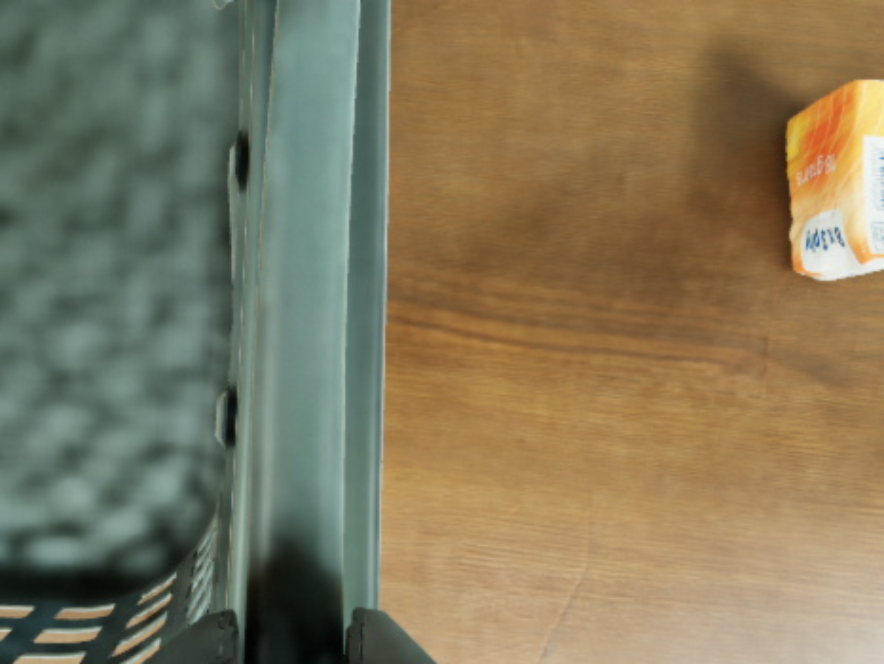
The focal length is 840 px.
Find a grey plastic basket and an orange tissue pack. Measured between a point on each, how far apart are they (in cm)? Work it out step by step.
Grey plastic basket: pixel (63, 6), depth ≈ 36.2 cm
Orange tissue pack: pixel (871, 128), depth ≈ 33.2 cm
Difference in the image plane ≈ 33.2 cm
Depth difference = 36.2 − 33.2 = 3.0 cm
Distance = √(difference in the image plane² + depth difference²) = √(33.2² + 3.0²) = 33.3 cm
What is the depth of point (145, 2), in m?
0.36
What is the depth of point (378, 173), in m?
0.10
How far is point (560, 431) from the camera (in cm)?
36.4
